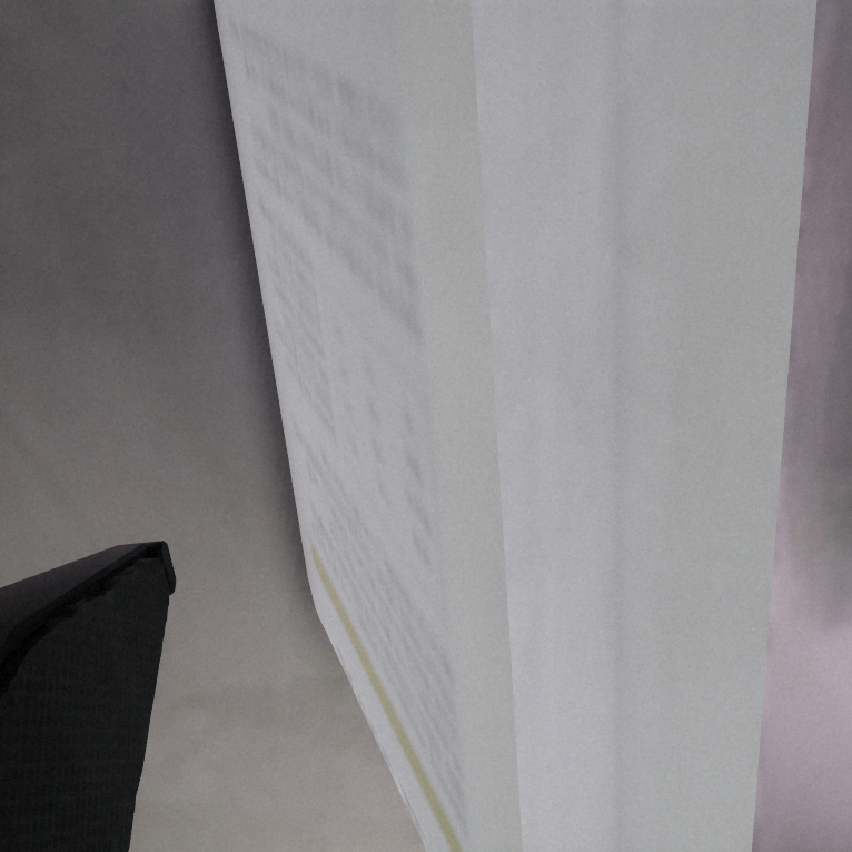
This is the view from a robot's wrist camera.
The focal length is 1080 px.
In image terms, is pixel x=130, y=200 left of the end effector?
yes

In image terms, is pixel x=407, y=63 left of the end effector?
yes

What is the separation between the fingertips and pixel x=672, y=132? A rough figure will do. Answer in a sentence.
The straight-line distance between the gripper tips and pixel x=672, y=132 is 4 centimetres.

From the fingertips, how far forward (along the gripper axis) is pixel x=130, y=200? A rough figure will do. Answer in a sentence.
Along the gripper's pointing direction, pixel x=130, y=200 lies ahead of the fingertips by 10 centimetres.

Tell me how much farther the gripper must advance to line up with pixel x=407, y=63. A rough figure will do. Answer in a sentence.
The forward offset of pixel x=407, y=63 from the gripper's fingertips along the gripper's axis is 1 centimetre.

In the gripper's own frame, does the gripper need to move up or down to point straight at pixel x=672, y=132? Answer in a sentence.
To aim directly at pixel x=672, y=132, the end effector must shift, in its own frame, up.

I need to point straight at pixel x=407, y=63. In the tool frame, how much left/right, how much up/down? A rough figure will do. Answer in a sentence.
To center pixel x=407, y=63 on the tool axis, the gripper moves 2 centimetres left and 5 centimetres up.

